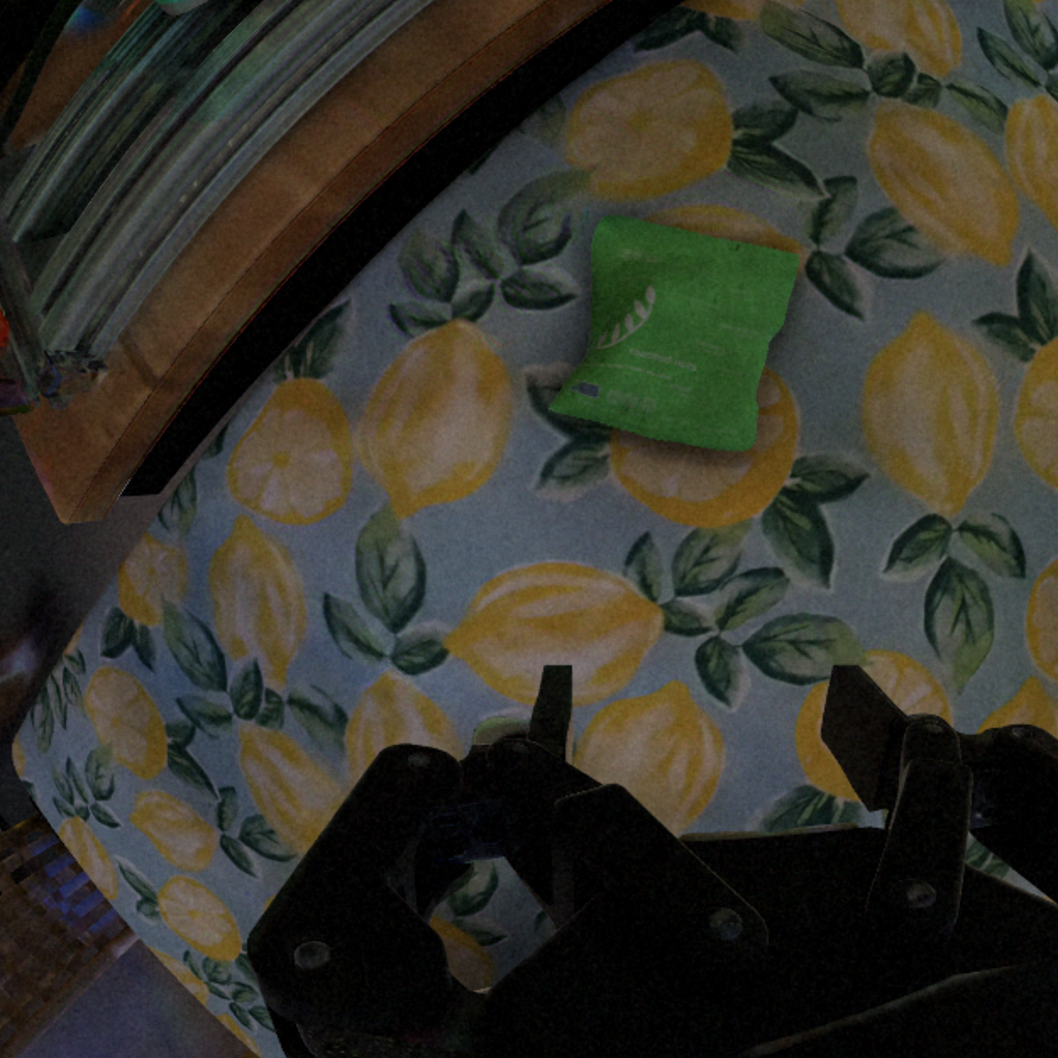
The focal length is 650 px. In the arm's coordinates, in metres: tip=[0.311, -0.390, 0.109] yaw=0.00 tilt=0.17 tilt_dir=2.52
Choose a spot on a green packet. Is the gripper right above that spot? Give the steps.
Green packet: at (698, 373)
Going straight down, the gripper lands at: (692, 604)
Offset right in the picture ≈ 0.000 m
Offset up in the picture ≈ 0.096 m
Picture right, in the arm's axes = (cos(yaw), sin(yaw)) = (cos(0.00), sin(0.00)) = (1.000, 0.000)
Picture up, in the arm's axes = (-sin(yaw), cos(yaw)) = (0.000, 1.000)
Move = offset right × picture right + offset up × picture up = 0.000 × (1.000, 0.000) + 0.096 × (0.000, 1.000) = (0.000, 0.096) m
Target = tip + move = (0.311, -0.390) + (0.000, 0.096) = (0.311, -0.294) m
Length of the move = √(0.000² + 0.096²) = 0.096 m
Lined up (within 0.02 m)? 0.096 ≥ 0.02, so no
